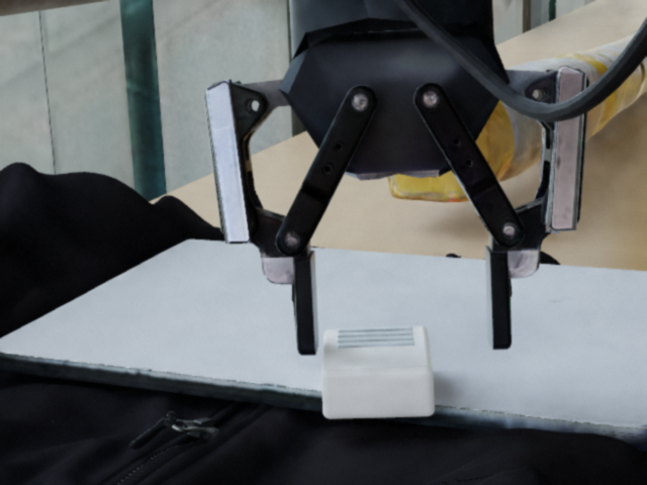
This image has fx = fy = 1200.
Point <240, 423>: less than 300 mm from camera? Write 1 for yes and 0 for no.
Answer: 0
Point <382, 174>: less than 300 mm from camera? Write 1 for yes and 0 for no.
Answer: 0
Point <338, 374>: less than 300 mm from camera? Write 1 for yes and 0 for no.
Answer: 0
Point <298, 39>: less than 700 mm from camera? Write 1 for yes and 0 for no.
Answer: 1
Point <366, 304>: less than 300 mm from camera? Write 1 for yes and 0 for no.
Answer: 0
